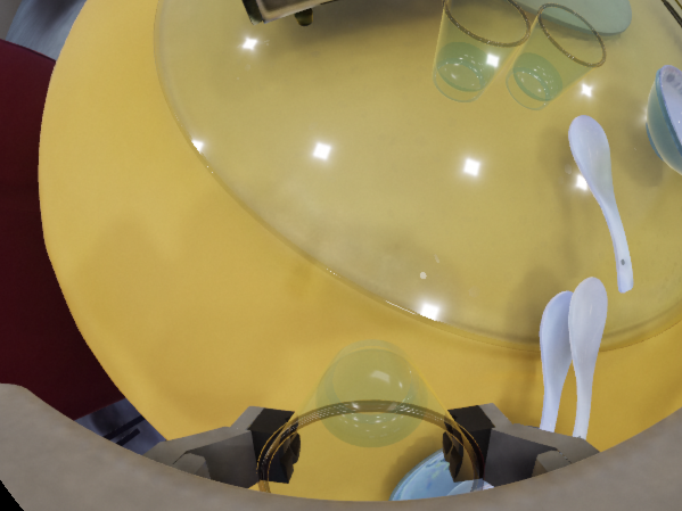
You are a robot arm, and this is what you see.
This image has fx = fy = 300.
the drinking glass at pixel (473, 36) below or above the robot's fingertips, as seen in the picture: Above
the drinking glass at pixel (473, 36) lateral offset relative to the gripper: Right by 5.2 cm
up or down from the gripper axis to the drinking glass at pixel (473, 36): Up
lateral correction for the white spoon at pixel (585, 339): Right
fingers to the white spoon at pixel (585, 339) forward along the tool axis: 8.3 cm
